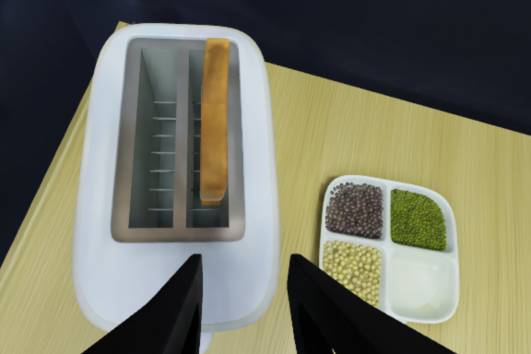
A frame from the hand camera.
Determine the displacement, expressed in the gripper frame, that brings the fingertips to the white divided tray at x=416, y=290. Roughly is fine.
21 centimetres right, then 19 centimetres down, then 17 centimetres forward
In the wrist camera's image, what's the vertical gap between the point at x=435, y=284 and the gripper's pointing direction? Roughly is fine.
18 centimetres down
Moving forward 10 centimetres along where it's aimed, does the hand stay short of the point at x=253, y=66? True or false?
True
